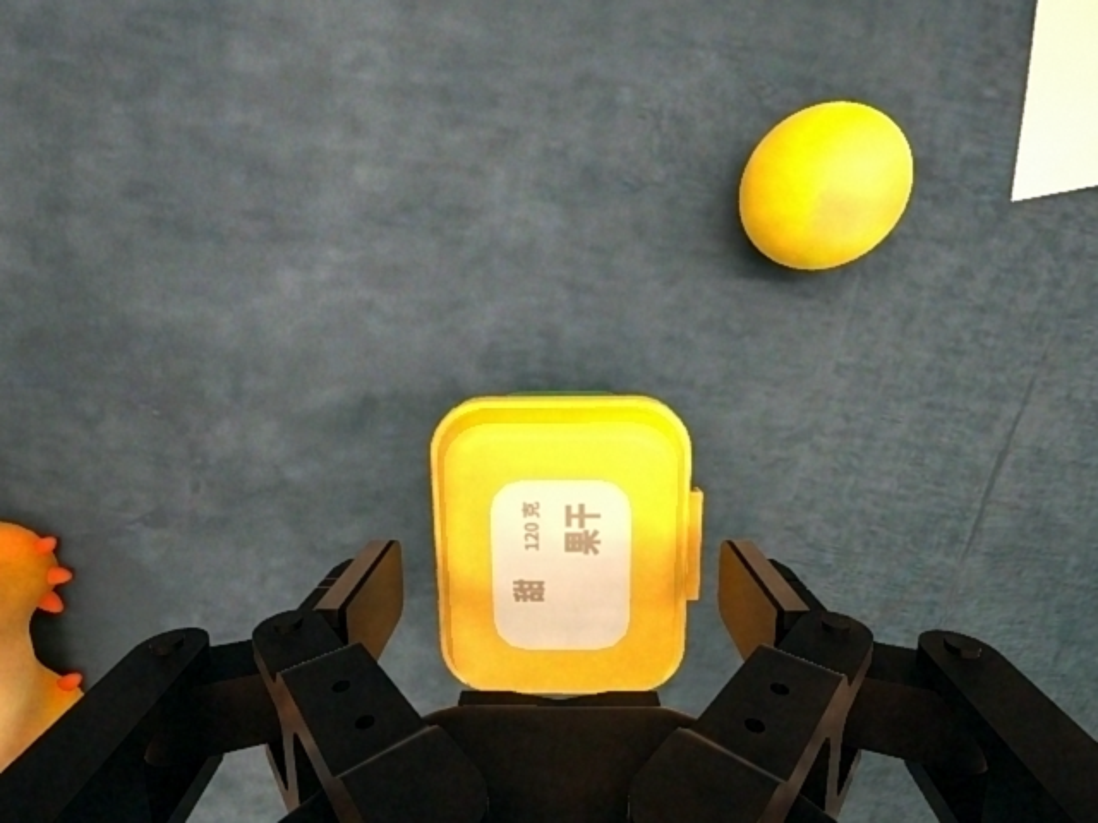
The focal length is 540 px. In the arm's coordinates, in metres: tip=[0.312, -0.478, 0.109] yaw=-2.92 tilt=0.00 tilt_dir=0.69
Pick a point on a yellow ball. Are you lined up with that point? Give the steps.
Yellow ball: at (803, 168)
Spot straight below the gripper: (560, 485)
Gap right in the image ≈ 0.071 m
Gap up in the image ≈ 0.109 m
Image right, in the arm's axes = (cos(yaw), sin(yaw)) = (cos(-2.92), sin(-2.92)) = (-0.976, -0.220)
Image up, in the arm's axes = (-sin(yaw), cos(yaw)) = (0.220, -0.976)
Move = gap right * image right + gap up * image up = 0.071 * (-0.976, -0.220) + 0.109 * (0.220, -0.976) = (-0.045, -0.122) m
Target = tip + move = (0.312, -0.478) + (-0.045, -0.122) = (0.267, -0.600) m
Length of the move = sqrt((-0.045)^2 + (-0.122)^2) = 0.130 m
Lined up (within 0.02 m)? 0.130 >= 0.02, so no
